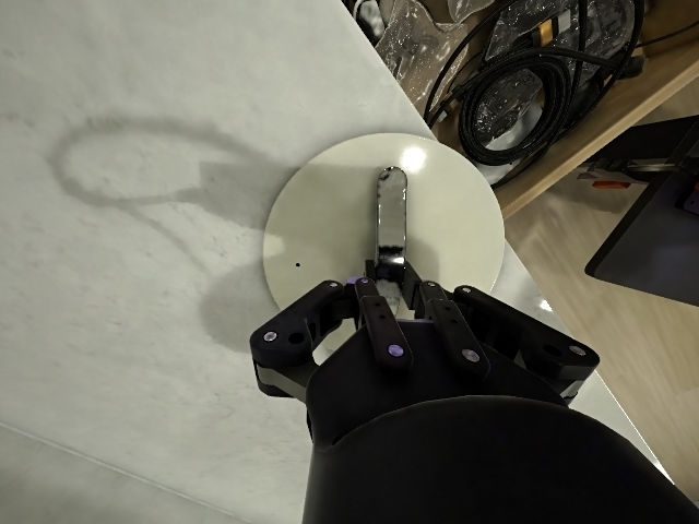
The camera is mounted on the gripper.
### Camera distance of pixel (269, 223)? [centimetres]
17.0 centimetres, roughly.

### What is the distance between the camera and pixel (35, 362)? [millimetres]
247 millimetres, roughly.

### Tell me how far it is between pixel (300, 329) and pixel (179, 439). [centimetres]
About 39.3 centimetres.

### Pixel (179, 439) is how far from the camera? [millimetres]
That's 305 millimetres.

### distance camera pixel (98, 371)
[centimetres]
Maybe 25.3 centimetres.

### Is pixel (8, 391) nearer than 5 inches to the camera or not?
no

